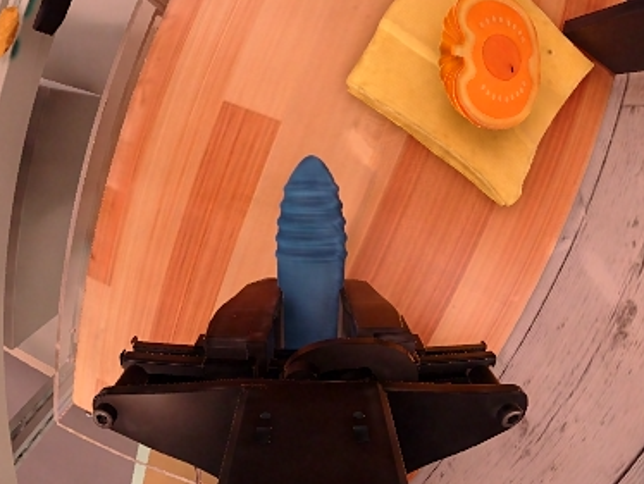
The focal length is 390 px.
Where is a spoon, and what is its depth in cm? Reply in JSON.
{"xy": [300, 223], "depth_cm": 12.0}
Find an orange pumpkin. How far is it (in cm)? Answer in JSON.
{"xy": [493, 64], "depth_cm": 14.1}
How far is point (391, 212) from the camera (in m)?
0.193
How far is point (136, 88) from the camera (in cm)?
17.7
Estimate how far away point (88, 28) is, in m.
0.451
